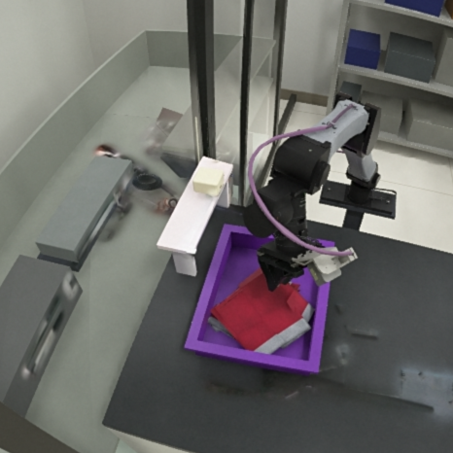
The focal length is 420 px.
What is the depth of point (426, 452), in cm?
81.6
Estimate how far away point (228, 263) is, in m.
1.054
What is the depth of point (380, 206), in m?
1.180
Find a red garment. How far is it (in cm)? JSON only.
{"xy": [286, 319], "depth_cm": 92.8}
